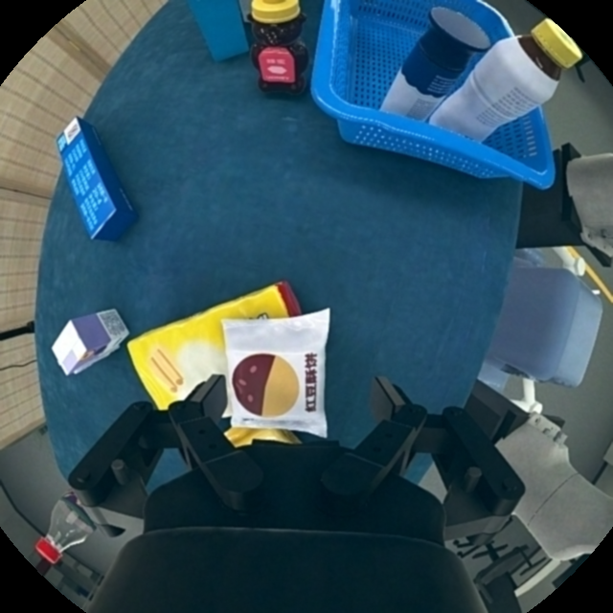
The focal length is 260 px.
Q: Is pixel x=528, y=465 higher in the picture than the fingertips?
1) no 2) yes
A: 1
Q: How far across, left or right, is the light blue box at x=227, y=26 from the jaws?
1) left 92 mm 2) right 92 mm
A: 1
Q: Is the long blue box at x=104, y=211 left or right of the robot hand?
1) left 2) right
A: 1
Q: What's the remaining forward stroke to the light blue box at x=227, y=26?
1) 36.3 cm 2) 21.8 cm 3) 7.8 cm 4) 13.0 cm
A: 3
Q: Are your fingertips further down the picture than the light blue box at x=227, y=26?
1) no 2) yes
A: 2
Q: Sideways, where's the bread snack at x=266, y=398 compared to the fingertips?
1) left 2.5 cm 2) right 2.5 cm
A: 1
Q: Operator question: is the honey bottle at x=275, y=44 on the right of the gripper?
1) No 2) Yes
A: 1
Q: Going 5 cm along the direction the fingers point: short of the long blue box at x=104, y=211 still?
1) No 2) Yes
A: 2
